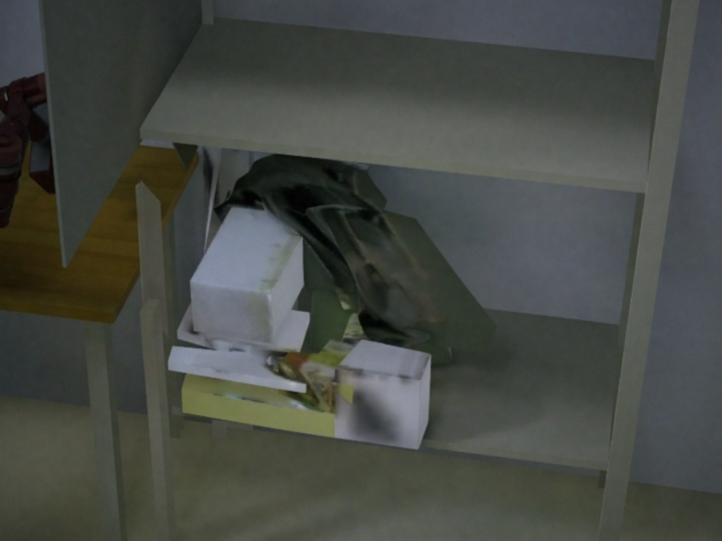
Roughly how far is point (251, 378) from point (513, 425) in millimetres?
524

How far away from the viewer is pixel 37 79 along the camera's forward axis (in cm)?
295.3

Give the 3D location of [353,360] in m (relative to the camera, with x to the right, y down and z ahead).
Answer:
(-0.015, 0.170, 3.137)

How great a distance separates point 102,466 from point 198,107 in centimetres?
80.3

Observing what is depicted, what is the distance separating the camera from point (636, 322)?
2.915 metres

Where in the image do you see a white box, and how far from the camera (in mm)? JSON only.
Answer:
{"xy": [247, 296], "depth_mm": 3184}

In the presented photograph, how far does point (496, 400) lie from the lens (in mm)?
3316

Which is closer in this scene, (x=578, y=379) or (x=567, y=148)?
(x=567, y=148)

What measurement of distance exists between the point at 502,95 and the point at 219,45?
564 mm

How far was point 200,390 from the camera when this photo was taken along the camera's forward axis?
10.590ft

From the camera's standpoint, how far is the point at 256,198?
3.390m

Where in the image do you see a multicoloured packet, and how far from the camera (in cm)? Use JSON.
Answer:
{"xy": [319, 373], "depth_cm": 315.4}

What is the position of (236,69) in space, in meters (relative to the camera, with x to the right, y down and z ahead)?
(-0.235, -0.380, 3.118)

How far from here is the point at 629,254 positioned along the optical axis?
339.3 centimetres

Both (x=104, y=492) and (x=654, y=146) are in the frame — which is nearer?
(x=654, y=146)

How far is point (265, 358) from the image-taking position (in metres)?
3.221

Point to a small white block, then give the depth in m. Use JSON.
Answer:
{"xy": [381, 398], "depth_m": 3.132}

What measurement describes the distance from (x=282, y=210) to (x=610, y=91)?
698mm

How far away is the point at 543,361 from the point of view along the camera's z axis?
3427 mm

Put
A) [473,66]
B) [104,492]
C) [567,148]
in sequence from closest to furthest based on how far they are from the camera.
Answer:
[567,148] < [473,66] < [104,492]
